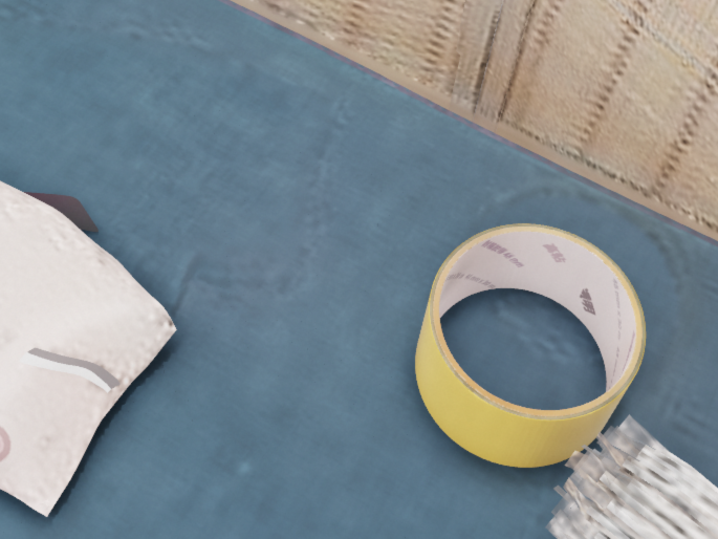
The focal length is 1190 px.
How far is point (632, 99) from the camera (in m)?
0.787
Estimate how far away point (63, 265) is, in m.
0.489
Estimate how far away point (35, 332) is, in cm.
47.1
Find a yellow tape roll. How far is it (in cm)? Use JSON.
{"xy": [549, 262], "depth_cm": 51.3}
